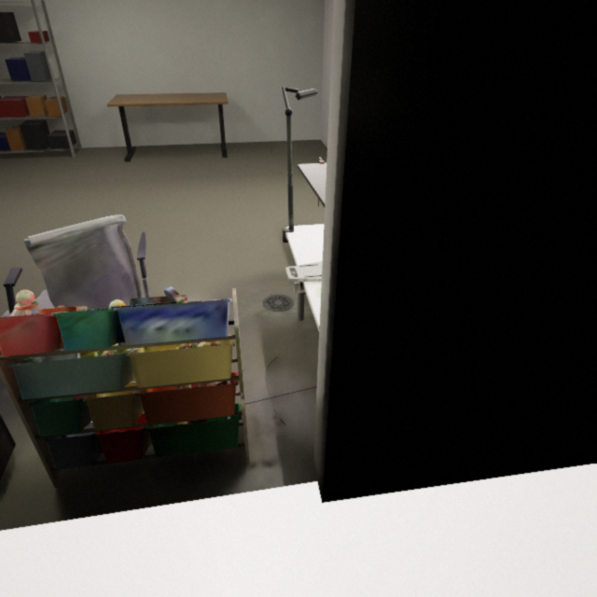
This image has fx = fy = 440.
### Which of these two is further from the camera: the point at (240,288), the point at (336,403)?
point at (240,288)

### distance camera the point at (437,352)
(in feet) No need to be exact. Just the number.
5

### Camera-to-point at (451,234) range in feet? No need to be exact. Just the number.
4

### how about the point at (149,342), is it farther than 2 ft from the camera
Yes

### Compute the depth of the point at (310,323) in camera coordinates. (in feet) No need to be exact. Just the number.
10

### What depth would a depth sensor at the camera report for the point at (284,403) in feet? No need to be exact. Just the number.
8

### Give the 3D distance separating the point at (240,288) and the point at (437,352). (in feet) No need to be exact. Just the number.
7

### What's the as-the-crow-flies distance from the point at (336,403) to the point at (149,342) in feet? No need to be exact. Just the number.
2

